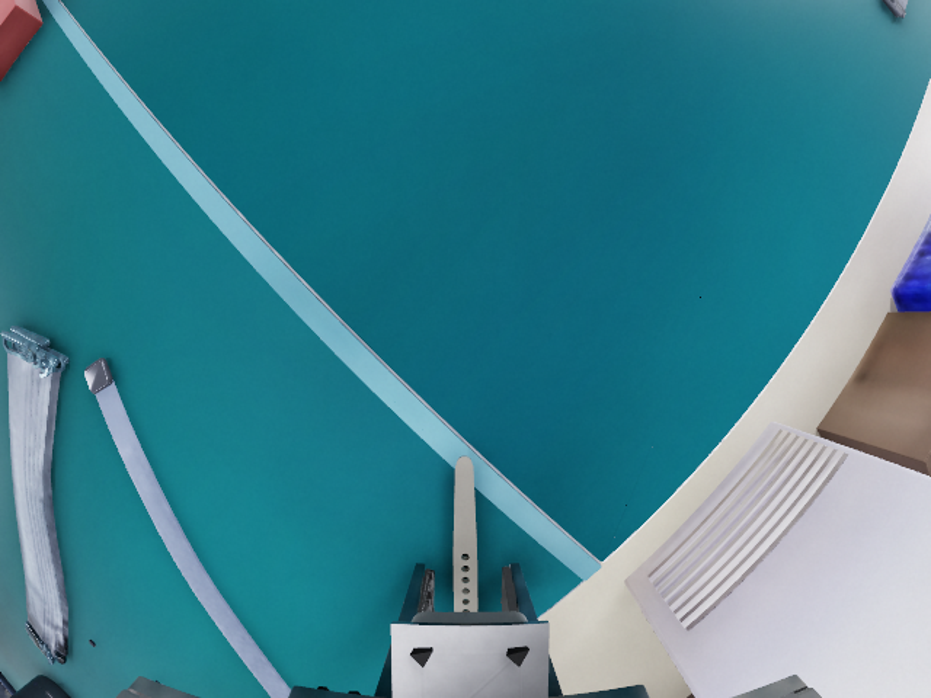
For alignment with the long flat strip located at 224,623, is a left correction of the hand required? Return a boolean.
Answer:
true
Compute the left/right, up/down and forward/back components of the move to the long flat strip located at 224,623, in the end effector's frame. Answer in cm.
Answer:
left: 12.2; down: 4.2; forward: 0.5
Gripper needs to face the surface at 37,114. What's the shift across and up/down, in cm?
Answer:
left: 27.0; up: 24.4
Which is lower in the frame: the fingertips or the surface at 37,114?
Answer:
the fingertips
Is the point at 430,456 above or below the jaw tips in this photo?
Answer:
above
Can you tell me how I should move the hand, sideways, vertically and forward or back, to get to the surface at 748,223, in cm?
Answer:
right: 12.3; up: 15.1; forward: 0.8
